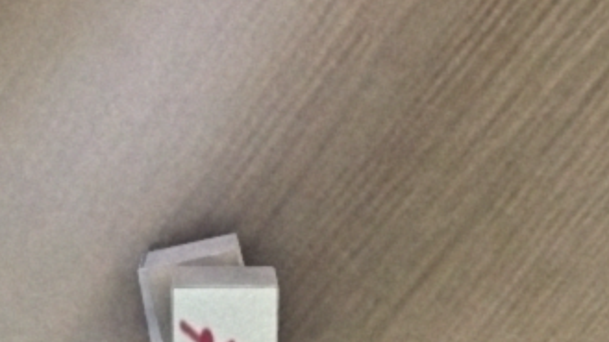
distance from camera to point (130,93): 0.21 metres
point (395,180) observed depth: 0.23 metres
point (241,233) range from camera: 0.23 metres
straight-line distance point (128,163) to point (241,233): 0.05 metres
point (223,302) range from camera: 0.18 metres
